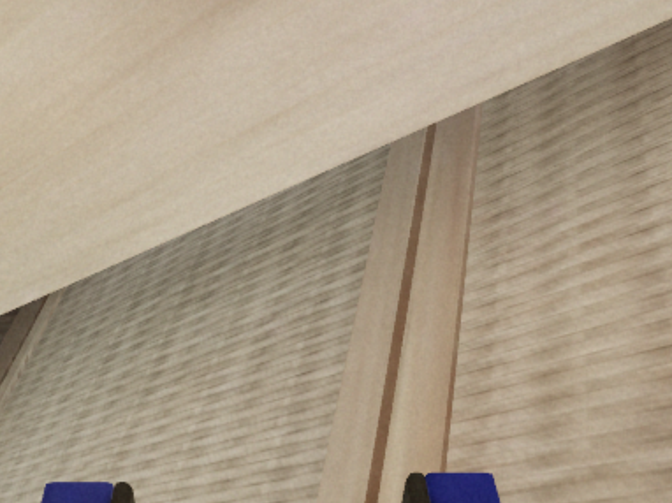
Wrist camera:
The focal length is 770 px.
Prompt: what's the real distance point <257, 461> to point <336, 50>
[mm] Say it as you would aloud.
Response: One hundred seventy-one millimetres

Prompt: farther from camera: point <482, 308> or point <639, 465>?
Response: Point <482, 308>

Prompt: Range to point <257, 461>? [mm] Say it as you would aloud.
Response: Three hundred twenty-four millimetres

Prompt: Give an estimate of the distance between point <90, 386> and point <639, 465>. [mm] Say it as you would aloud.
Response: Three hundred fifty-seven millimetres

